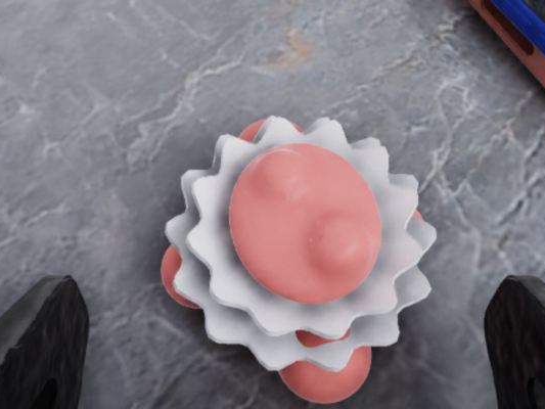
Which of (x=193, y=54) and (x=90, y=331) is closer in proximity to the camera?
(x=90, y=331)

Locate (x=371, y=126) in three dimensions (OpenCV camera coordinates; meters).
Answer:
(0.029, -0.023, 0.144)

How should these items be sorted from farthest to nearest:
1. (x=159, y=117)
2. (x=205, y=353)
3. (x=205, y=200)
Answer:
(x=159, y=117) > (x=205, y=353) > (x=205, y=200)

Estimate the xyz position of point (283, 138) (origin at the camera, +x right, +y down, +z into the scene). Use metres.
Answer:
(0.002, -0.014, 0.102)

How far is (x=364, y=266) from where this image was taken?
0.086 metres

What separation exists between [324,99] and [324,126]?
48 mm

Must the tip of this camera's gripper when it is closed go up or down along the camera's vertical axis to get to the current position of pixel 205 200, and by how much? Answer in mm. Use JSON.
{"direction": "up", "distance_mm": 19}

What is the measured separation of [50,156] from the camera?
5.34 inches

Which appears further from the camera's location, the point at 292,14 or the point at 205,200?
the point at 292,14

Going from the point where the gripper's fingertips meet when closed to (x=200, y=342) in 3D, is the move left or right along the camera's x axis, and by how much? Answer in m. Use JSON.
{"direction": "left", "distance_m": 0.020}

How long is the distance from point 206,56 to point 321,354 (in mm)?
99

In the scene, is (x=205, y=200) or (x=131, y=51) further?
(x=131, y=51)

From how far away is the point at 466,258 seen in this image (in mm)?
130

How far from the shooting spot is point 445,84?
151 mm

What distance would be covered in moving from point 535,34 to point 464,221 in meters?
0.057

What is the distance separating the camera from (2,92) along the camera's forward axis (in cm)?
14.3

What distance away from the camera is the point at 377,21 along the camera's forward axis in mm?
159

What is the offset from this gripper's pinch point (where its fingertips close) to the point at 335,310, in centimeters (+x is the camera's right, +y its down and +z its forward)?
(0.8, 0.1, -1.2)

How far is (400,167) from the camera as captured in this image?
0.458ft

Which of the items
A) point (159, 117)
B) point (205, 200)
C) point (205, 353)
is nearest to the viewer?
point (205, 200)

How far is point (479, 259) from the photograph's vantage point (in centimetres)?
13.0

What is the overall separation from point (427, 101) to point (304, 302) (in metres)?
0.088

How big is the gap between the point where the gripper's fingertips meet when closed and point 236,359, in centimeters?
2.7

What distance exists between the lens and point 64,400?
92 mm

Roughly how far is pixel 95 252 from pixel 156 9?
0.268ft

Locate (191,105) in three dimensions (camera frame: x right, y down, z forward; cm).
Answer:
(-2.4, -2.9, 14.4)

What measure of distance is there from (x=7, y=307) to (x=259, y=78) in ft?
0.305
